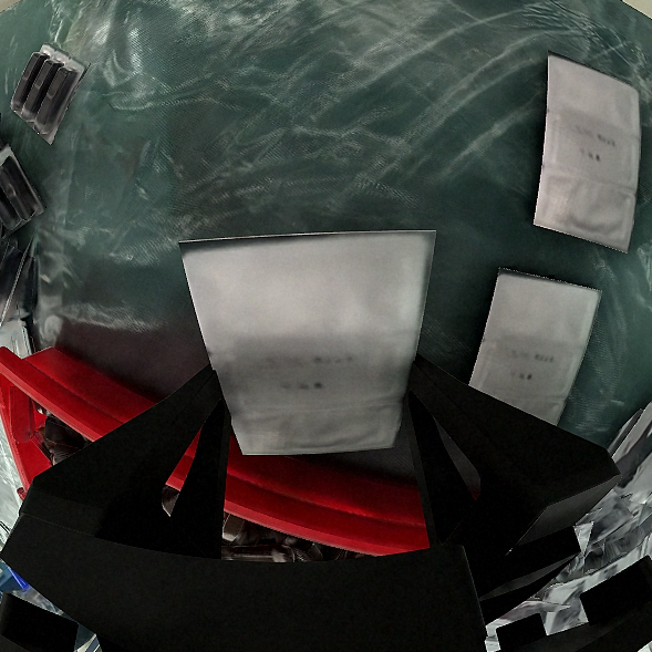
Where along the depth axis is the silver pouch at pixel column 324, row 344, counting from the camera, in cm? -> 9.4
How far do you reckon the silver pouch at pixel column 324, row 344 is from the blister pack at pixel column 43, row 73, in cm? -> 29.1
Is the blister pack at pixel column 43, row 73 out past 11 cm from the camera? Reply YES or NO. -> YES.
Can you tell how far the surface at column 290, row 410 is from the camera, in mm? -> 111
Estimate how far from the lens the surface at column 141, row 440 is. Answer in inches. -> 2.4
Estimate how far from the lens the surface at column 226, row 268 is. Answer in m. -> 0.078
